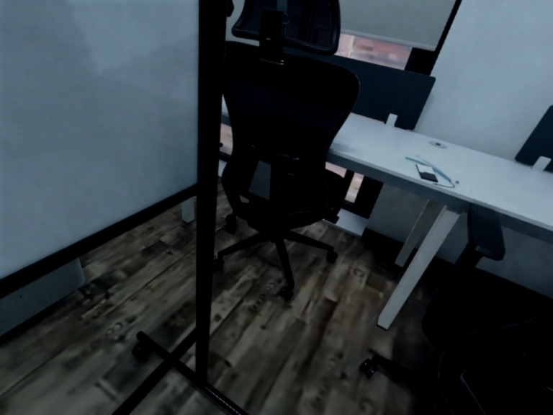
### What's the z-distance of the chair at x=296, y=102 from the camera?
938 millimetres

### Find the depth of the point at x=82, y=155.
289 millimetres

### Is the point at x=343, y=25 in front of the point at x=368, y=333, as seen from the camera?
no

### What is the depth value of the point at x=149, y=256?
1427 millimetres

